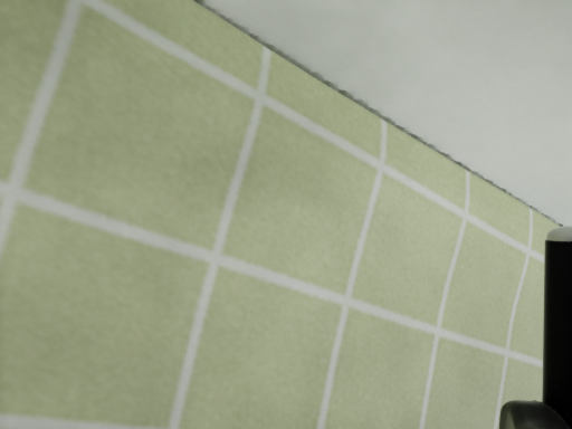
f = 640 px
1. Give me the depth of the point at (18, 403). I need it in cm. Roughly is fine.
11 centimeters
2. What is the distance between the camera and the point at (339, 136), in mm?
170 millimeters
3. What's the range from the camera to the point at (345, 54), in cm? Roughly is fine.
15 centimeters
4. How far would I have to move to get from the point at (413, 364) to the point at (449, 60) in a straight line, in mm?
97 millimeters
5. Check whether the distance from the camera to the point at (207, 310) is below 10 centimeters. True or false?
false
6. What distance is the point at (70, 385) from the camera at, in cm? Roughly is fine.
12 centimeters
